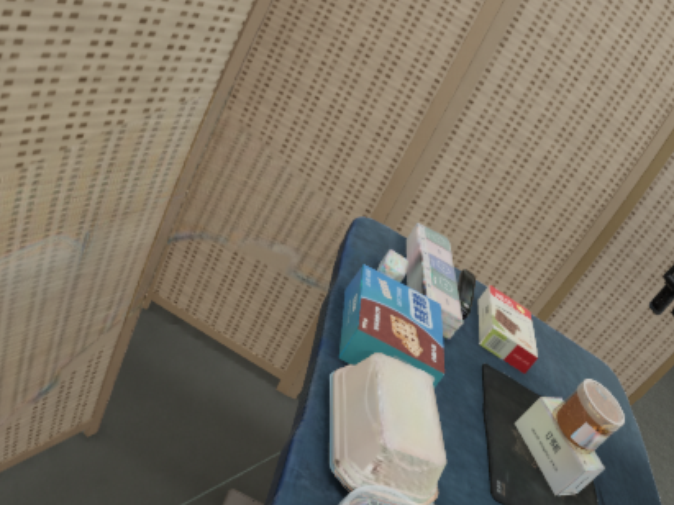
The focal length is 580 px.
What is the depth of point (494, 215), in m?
1.324
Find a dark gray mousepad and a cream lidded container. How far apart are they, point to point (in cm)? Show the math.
Dark gray mousepad: at (515, 464), depth ≈ 71.5 cm
Cream lidded container: at (387, 399), depth ≈ 59.1 cm
Difference in the image plane ≈ 23.4 cm
Depth difference = 71.5 - 59.1 = 12.4 cm
Straight-line distance = √(difference in the image plane² + depth difference²) = √(23.4² + 12.4²) = 26.5 cm
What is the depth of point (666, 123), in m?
1.104
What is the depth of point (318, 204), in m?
1.413
